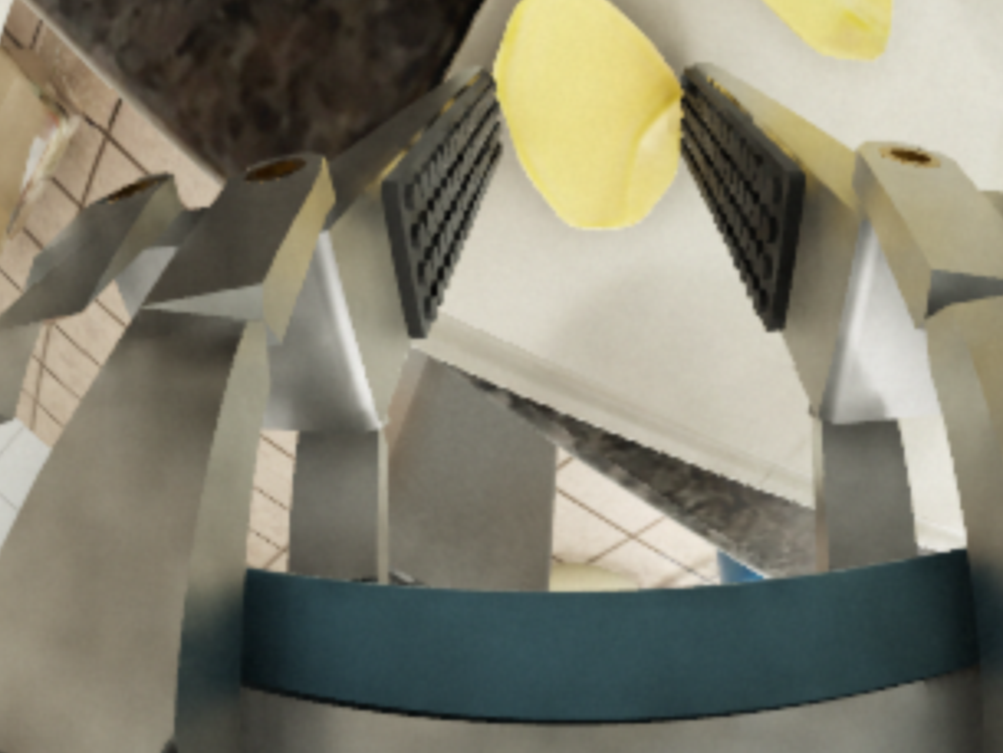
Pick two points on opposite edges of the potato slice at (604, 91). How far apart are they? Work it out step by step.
True size ≈ 3.8 cm
Opposite edges: (517, 157), (657, 52)
Apparent size = sqrt((657 - 517)^2 + (157 - 52)^2) = 175 px
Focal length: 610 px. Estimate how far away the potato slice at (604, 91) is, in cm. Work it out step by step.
Distance from the camera = focal length * true size / apparent size = 610 * 3.8 / 175 = 13.2 cm
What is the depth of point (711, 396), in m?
0.183
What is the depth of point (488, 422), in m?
0.457
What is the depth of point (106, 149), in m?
1.036
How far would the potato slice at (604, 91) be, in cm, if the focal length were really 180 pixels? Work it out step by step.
Distance from the camera = focal length * true size / apparent size = 180 * 3.8 / 175 = 3.9 cm
